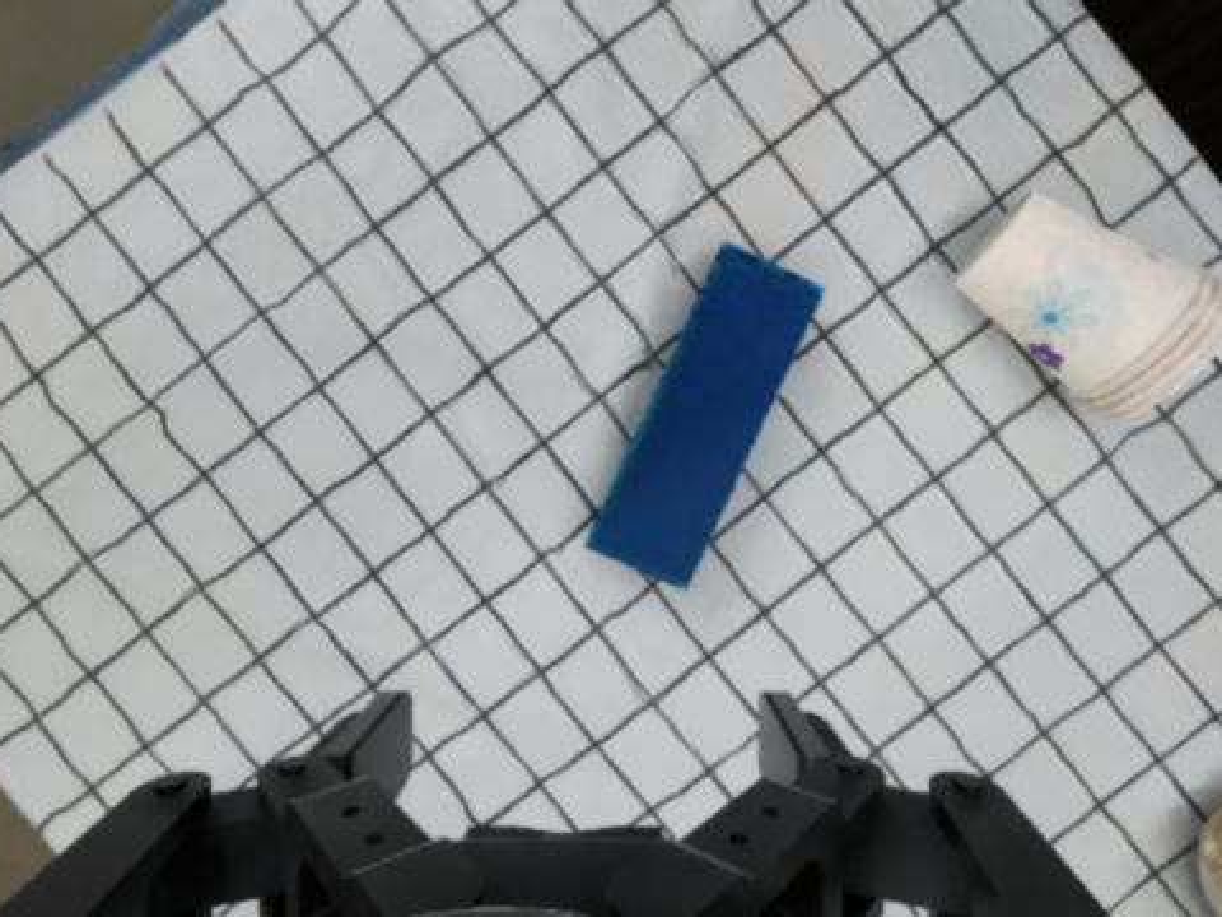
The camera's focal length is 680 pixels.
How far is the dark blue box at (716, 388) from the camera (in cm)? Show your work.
Actual span ≈ 15.6 cm
Edge pixels: (635, 567), (774, 265)
Apparent span = sqrt((774 - 635)^2 + (567 - 265)^2) = 332 px
Depth = focal length * actual span / apparent span = 680 * 15.6 / 332 = 32.0 cm
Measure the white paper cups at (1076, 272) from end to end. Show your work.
Actual span ≈ 9.8 cm
Edge pixels: (1011, 209), (1157, 351)
Apparent span = sqrt((1157 - 1011)^2 + (351 - 209)^2) = 204 px
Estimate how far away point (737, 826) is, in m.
0.096
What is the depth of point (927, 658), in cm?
35.6
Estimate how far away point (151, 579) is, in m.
0.356
